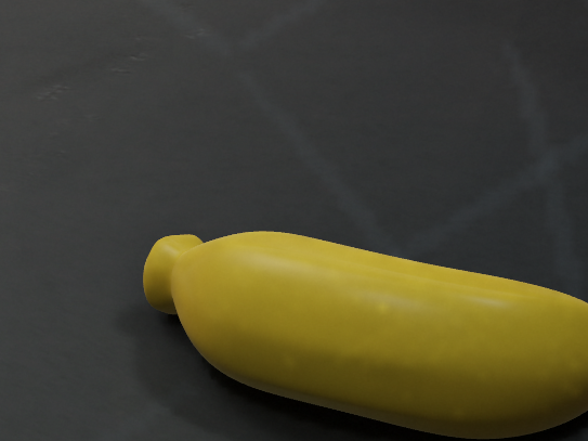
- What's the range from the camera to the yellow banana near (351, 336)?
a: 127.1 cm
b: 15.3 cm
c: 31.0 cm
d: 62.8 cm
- c
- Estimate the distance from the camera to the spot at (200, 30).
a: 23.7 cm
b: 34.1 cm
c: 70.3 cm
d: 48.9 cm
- d
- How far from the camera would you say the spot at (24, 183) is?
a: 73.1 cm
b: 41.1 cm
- b
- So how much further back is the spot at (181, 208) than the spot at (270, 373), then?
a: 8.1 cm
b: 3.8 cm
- a
